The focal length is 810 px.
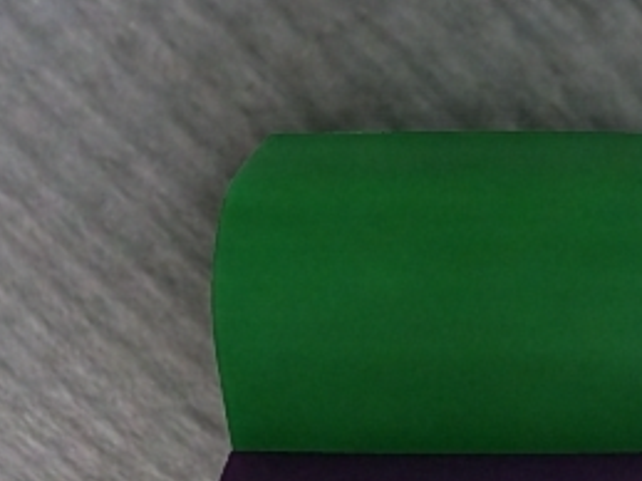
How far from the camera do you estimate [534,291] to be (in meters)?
0.092

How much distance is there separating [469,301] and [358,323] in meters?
0.013

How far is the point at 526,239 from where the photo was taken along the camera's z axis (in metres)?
0.094

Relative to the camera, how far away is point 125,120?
0.131 m

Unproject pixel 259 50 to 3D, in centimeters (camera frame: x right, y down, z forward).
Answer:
(-1.0, -2.9, 12.3)

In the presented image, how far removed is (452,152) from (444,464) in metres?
0.042

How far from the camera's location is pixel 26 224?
14.1 cm

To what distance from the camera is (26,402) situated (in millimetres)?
157

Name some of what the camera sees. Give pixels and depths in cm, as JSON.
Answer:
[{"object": "green block", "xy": [596, 318], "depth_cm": 9.0}]

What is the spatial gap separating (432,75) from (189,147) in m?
0.040

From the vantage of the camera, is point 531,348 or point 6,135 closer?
point 531,348

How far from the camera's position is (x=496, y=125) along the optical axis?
0.398 ft

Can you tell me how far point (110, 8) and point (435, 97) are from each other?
0.175 feet

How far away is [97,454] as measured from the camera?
15.9 cm

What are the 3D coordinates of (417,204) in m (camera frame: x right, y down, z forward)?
(0.012, -0.004, 0.099)

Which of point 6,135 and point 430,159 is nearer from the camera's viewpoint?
point 430,159

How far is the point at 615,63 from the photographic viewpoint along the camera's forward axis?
0.114m
